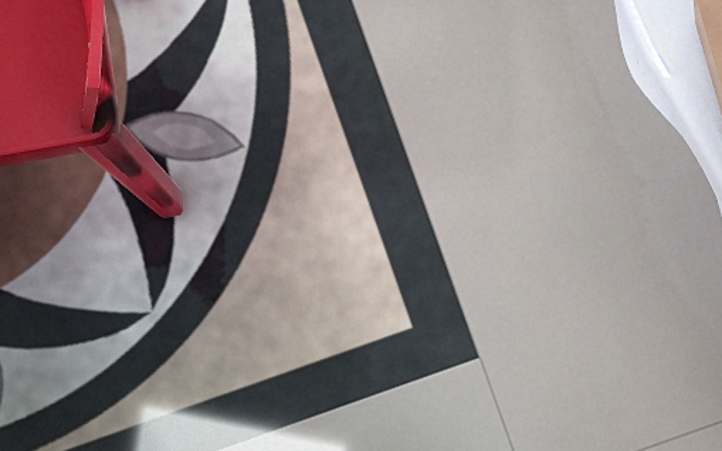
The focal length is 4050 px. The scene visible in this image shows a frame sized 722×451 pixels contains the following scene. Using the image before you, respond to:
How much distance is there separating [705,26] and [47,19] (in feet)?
2.890

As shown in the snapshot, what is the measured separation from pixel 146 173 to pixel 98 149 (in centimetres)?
12.5

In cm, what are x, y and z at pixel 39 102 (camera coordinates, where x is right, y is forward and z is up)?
(-38.6, 485.1, 14.7)

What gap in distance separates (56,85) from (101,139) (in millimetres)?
87

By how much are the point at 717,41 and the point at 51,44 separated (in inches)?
34.80

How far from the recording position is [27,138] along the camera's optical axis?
4.841m

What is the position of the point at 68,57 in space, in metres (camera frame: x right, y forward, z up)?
(-0.351, 4.863, 0.202)

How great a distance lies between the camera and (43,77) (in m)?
4.860

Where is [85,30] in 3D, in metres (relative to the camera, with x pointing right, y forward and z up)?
(-0.331, 4.870, 0.235)

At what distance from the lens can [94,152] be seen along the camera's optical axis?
191.38 inches

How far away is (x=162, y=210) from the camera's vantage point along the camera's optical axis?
5.073 m

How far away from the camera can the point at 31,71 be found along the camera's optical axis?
486.3cm

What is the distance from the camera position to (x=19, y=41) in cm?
487.5

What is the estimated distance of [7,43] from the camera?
487.6cm

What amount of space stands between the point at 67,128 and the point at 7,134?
2.84 inches

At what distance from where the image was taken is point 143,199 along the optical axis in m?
5.028

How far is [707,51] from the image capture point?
4.493 metres

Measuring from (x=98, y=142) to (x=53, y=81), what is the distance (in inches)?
3.66
